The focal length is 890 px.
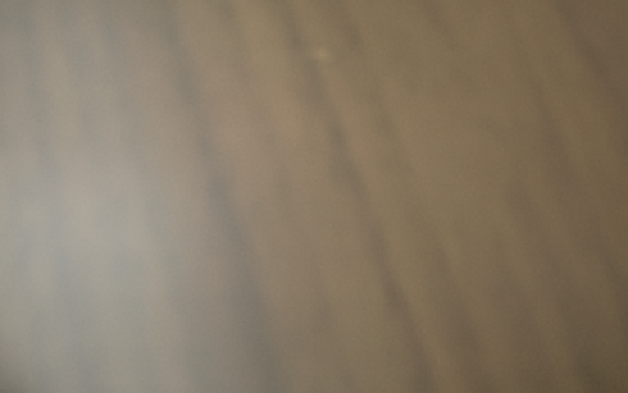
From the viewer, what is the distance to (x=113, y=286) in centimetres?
9.1

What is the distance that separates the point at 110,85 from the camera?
3.94 inches

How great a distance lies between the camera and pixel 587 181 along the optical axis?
0.095 m

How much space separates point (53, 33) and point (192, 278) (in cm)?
3.5

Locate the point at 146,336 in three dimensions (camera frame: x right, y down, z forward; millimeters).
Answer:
(-17, 14, 89)

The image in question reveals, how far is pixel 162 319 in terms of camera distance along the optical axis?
0.090 m

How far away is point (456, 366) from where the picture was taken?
0.088 meters

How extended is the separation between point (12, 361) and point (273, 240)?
2.9 centimetres

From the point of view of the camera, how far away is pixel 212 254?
9.2 cm

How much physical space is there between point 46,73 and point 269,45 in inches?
1.02

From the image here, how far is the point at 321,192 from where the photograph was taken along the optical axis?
9.5 cm

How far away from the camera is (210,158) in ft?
0.317

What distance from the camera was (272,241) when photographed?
9.3 centimetres

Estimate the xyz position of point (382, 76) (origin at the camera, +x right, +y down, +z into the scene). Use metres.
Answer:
(0.008, -0.014, 0.100)

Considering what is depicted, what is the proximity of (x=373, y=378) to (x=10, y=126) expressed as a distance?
0.160 ft

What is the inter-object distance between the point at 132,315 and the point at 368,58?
39 millimetres

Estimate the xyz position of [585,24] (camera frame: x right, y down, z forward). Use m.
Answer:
(0.031, -0.020, 0.103)

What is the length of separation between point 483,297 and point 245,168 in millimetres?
29
